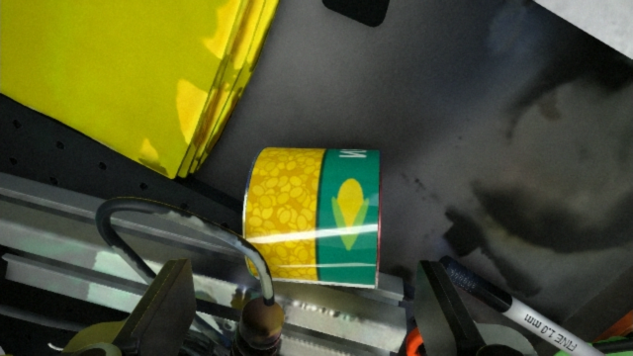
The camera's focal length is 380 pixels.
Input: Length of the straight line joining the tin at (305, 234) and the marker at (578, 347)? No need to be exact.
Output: Looks like 0.19 meters.
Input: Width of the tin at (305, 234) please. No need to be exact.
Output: 0.06 meters wide.
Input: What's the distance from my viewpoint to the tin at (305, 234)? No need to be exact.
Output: Looks like 0.15 meters.
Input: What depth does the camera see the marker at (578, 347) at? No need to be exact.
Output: 0.22 meters.
